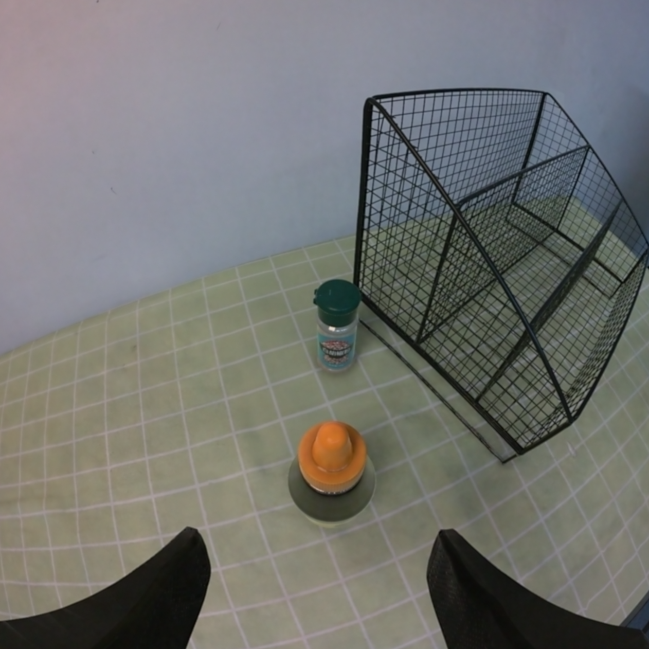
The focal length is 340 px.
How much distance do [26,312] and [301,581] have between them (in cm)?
46.3

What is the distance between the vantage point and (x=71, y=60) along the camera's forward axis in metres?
0.168

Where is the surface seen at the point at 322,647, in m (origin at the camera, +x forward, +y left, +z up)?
(0.180, 0.002, -0.258)

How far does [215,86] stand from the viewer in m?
0.252

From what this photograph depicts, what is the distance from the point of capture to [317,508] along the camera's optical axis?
0.546 ft

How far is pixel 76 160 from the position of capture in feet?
0.794

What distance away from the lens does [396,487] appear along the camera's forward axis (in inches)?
10.45

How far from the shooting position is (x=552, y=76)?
0.337m

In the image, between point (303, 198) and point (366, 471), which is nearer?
point (366, 471)

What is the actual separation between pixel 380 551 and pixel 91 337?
0.413m

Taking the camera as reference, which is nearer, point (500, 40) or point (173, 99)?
point (173, 99)

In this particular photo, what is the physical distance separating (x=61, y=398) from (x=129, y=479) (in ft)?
0.494

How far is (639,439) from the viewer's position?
26.2 cm

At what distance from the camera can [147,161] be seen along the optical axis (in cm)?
28.1

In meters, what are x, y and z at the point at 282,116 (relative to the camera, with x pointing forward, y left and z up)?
(0.303, 0.044, 0.217)

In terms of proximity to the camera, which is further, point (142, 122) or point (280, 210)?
point (280, 210)

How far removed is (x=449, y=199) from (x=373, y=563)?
10.88 inches
